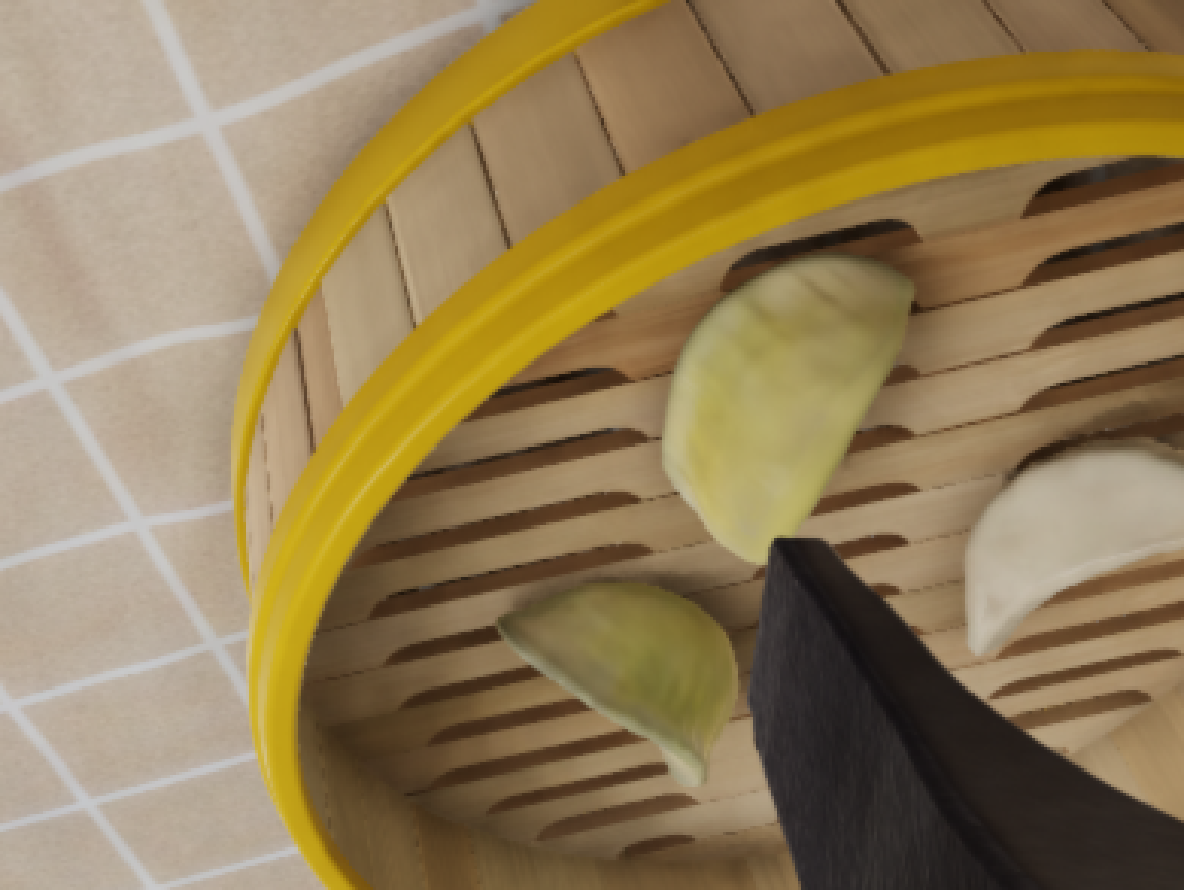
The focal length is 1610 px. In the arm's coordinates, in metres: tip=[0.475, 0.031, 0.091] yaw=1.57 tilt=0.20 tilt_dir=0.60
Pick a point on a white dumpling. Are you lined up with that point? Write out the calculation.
White dumpling: pixel (1139, 499)
Where the gripper would land: (275, 38)
Error right in the image: about 0.140 m
Error up in the image: about -0.069 m
Image right, in the arm's axes = (cos(yaw), sin(yaw)) = (cos(1.57), sin(1.57)) = (0.001, 1.000)
Image up, in the arm's axes = (-sin(yaw), cos(yaw)) = (-1.000, 0.001)
Move = error right * image right + error up * image up = 0.140 * (0.001, 1.000) + (-0.069) * (-1.000, 0.001) = (0.069, 0.140) m
New position = tip + move = (0.475, 0.031) + (0.069, 0.140) = (0.544, 0.171) m
Distance to move = sqrt(0.069^2 + 0.140^2) = 0.156 m
Lined up (within 0.02 m)? 0.156 >= 0.02, so no
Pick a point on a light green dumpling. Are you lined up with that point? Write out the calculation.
Light green dumpling: pixel (784, 390)
Where the gripper would land: (275, 38)
Error right in the image: about 0.074 m
Error up in the image: about -0.039 m
Image right, in the arm's axes = (cos(yaw), sin(yaw)) = (cos(1.57), sin(1.57)) = (0.001, 1.000)
Image up, in the arm's axes = (-sin(yaw), cos(yaw)) = (-1.000, 0.001)
Move = error right * image right + error up * image up = 0.074 * (0.001, 1.000) + (-0.039) * (-1.000, 0.001) = (0.039, 0.074) m
New position = tip + move = (0.475, 0.031) + (0.039, 0.074) = (0.514, 0.105) m
Distance to move = sqrt(0.039^2 + 0.074^2) = 0.084 m
Lined up (within 0.02 m)? 0.084 >= 0.02, so no
